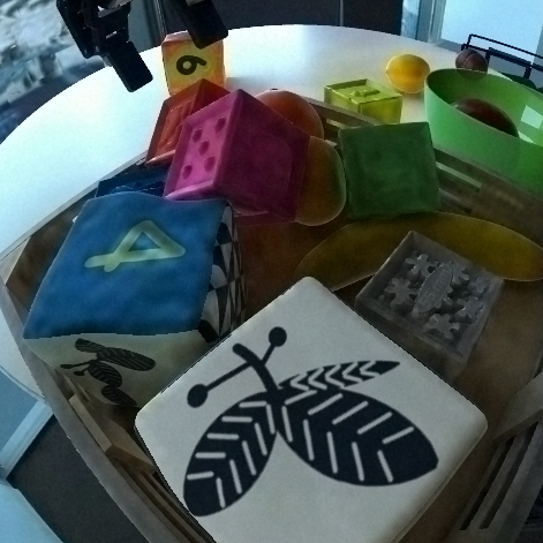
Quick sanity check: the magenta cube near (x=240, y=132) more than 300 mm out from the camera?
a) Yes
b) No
b)
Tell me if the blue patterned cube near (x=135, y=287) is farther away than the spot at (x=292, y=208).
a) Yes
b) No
b)
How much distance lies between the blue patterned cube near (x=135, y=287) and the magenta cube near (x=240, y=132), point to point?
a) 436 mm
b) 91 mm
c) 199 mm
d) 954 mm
b)
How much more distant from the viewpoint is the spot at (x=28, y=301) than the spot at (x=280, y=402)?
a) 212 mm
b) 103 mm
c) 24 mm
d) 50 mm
b)
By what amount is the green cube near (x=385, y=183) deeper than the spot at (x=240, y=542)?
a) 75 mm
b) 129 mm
b)
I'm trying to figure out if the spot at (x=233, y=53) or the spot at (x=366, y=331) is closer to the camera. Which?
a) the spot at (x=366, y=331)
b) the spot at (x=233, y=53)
a)
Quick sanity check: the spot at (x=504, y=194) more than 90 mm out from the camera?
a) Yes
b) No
a)
